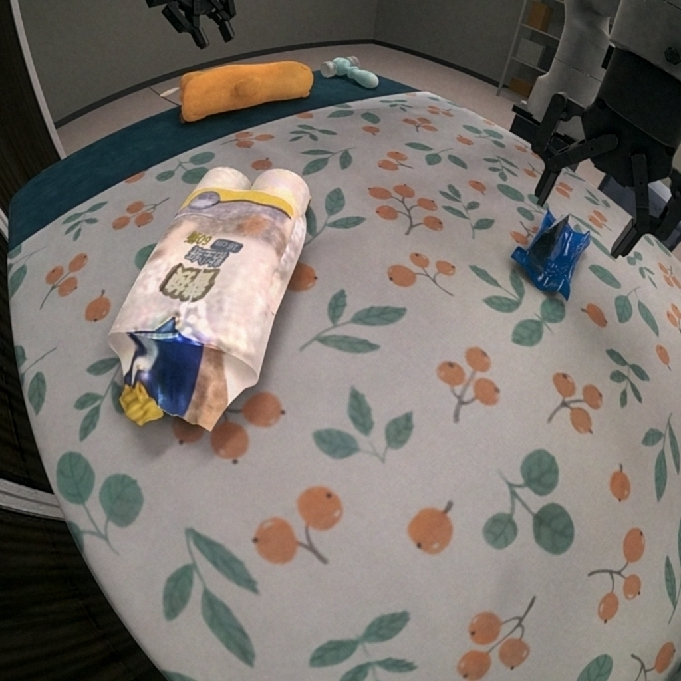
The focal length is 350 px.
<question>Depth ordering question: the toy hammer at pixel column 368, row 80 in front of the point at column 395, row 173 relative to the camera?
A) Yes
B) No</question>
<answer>B</answer>
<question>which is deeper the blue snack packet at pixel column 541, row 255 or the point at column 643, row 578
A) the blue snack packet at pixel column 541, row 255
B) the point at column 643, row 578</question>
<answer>A</answer>
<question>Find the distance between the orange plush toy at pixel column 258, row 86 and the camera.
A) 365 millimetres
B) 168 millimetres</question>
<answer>A</answer>
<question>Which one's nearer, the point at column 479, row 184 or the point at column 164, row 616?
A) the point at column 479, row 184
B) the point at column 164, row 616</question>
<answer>B</answer>
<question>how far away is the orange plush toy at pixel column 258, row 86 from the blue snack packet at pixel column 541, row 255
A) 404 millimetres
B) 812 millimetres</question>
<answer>A</answer>
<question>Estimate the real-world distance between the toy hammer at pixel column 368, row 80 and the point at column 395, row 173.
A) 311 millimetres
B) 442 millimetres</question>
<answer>A</answer>
